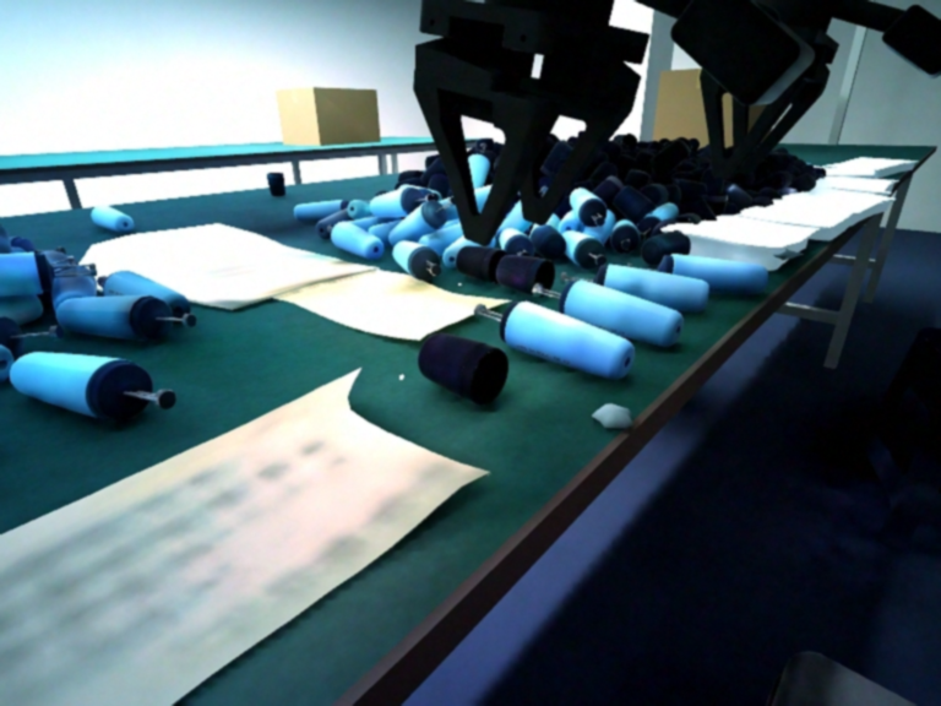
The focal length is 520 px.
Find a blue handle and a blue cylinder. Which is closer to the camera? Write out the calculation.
Blue handle: at (143, 313), depth ~ 39.6 cm
Blue cylinder: at (131, 391), depth ~ 29.7 cm
Comparison: 29.7 < 39.6
Answer: blue cylinder
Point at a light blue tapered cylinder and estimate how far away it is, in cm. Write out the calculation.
Position in the image: (577, 337)
Edges: (545, 359), (560, 313)
Size in the image = sqrt((560 - 545)**2 + (359 - 313)**2) = 48 px
True size ~ 3.3 cm
Distance from the camera = focal length * true size / size in the image = 520 * 3.3 / 48 = 35.8 cm
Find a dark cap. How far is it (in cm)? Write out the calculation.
Position in the image: (482, 378)
Edges: (419, 353), (505, 382)
Size in the image = sqrt((505 - 419)**2 + (382 - 353)**2) = 91 px
True size ~ 5.7 cm
Distance from the camera = focal length * true size / size in the image = 520 * 5.7 / 91 = 32.6 cm
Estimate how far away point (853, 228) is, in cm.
79.9
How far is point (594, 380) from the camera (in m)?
0.34
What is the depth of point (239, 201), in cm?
112.0
